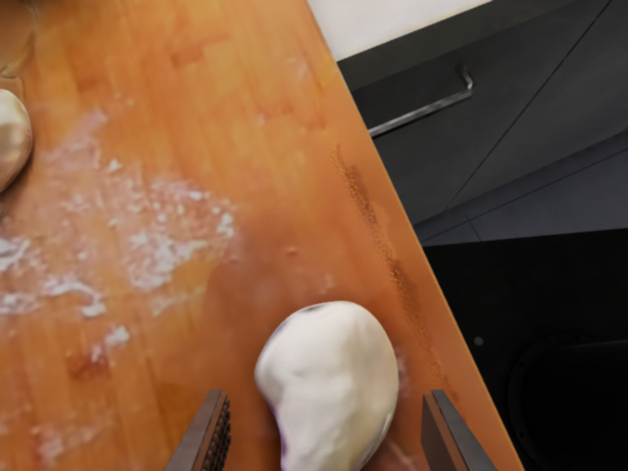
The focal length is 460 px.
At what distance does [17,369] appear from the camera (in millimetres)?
216

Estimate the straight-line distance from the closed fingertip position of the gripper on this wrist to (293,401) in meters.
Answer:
0.01

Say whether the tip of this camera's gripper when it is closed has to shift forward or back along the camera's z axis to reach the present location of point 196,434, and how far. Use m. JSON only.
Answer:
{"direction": "back", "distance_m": 0.036}

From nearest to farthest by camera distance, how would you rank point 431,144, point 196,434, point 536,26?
1. point 196,434
2. point 536,26
3. point 431,144

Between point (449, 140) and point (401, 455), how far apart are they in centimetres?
45.9

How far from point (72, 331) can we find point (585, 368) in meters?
0.50

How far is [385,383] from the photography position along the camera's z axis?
194 millimetres

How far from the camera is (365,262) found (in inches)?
9.06

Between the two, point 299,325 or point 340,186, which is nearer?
point 299,325

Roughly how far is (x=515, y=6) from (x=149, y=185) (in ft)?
0.90

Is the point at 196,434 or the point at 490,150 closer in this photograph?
the point at 196,434

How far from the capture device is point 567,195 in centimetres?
111.0

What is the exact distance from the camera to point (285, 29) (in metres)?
0.27

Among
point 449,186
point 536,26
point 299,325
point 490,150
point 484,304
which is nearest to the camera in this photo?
point 299,325

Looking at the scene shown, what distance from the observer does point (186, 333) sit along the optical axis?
0.22 meters

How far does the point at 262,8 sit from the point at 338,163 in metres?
0.11

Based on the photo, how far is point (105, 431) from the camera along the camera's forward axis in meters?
0.21

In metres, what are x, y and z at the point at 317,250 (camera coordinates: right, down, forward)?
(0.002, 0.008, 0.232)

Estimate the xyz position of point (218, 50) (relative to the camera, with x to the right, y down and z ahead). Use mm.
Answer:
(-55, -108, 267)

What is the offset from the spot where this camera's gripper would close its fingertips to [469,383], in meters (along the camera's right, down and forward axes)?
(0.068, 0.004, 0.037)

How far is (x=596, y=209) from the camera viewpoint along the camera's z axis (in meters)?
1.10

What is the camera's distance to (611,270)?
26.69 inches

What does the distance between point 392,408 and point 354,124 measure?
147 millimetres

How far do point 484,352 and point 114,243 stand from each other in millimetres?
559

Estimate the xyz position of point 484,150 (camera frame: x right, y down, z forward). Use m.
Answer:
(0.259, -0.130, 0.695)

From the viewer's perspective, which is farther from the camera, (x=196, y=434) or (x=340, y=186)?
(x=340, y=186)

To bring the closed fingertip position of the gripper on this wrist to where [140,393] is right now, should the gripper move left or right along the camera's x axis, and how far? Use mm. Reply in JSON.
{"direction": "left", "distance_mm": 85}
